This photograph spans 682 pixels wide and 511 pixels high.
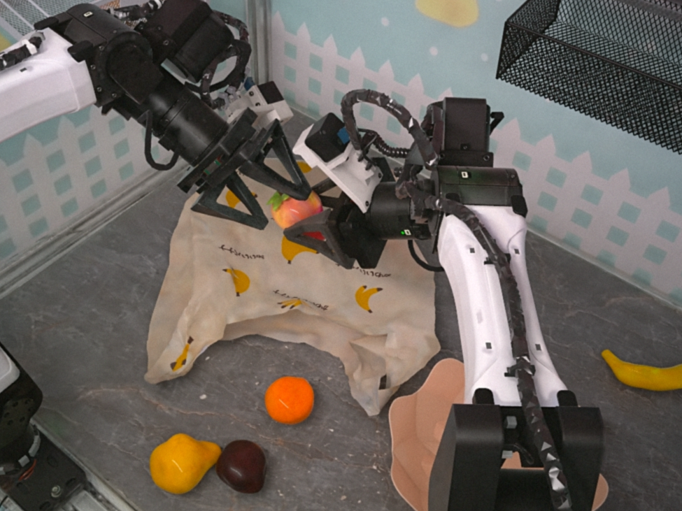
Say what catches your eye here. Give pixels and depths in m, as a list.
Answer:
- small yellow banana (636, 375): 0.959 m
- black wire basket (541, 31): 0.933 m
- small orange (280, 398): 0.884 m
- dark purple round fruit (235, 461): 0.830 m
- large yellow fruit (176, 470): 0.810 m

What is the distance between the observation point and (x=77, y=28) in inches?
24.49

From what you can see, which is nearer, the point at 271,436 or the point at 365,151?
the point at 365,151

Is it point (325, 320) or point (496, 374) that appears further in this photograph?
point (325, 320)

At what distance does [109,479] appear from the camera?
33.51 inches

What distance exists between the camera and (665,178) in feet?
3.330

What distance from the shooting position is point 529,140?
3.682ft

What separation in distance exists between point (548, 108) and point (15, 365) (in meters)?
0.794

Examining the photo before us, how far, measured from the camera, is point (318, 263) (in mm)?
1042

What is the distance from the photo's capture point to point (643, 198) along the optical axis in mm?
1054

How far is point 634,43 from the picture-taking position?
903 mm

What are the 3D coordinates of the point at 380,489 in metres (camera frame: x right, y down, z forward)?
(0.047, 0.278, 0.860)

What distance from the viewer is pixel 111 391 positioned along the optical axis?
930mm

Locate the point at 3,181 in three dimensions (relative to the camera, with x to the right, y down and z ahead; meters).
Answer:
(-0.489, -0.107, 1.043)

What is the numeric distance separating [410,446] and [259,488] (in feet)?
0.606

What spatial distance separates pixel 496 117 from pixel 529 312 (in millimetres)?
260

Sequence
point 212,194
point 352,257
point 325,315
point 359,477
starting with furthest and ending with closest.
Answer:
point 325,315
point 359,477
point 212,194
point 352,257

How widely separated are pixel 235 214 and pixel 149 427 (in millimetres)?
311
